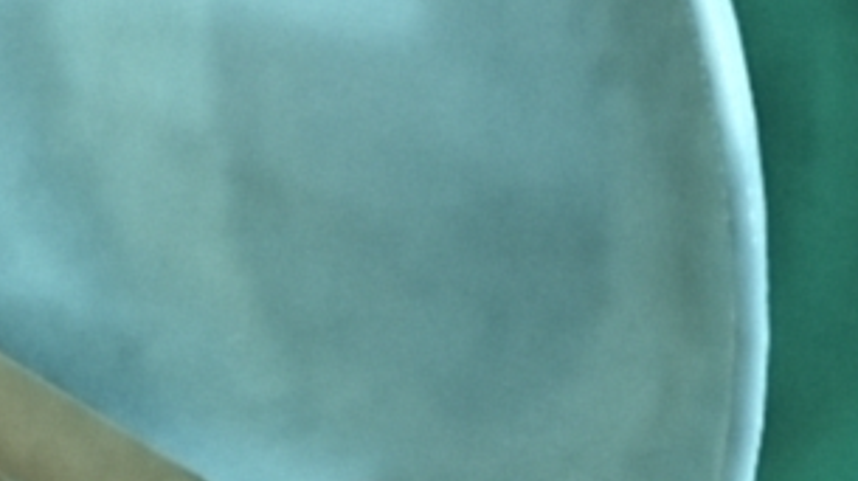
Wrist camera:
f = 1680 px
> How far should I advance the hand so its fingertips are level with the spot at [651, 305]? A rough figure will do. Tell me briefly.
Approximately 4 centimeters.
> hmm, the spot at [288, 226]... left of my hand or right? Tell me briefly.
The answer is left.
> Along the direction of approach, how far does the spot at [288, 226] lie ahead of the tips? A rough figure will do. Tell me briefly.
Estimated 7 centimeters.
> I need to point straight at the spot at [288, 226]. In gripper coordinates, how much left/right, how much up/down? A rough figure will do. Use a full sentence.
It's 4 centimeters to the left and 2 centimeters down in the gripper's frame.
